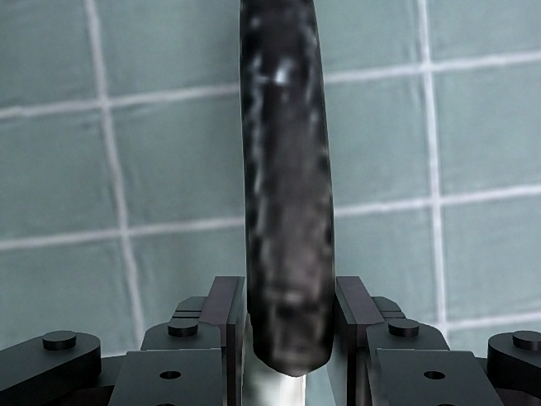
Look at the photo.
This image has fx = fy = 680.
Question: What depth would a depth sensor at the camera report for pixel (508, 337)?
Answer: about 4.2 in

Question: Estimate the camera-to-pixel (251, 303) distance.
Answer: about 5.4 in

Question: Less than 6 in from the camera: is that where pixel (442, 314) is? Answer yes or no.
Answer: no

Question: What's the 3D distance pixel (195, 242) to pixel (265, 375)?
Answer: about 3.1 in

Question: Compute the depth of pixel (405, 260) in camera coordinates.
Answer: about 8.2 in

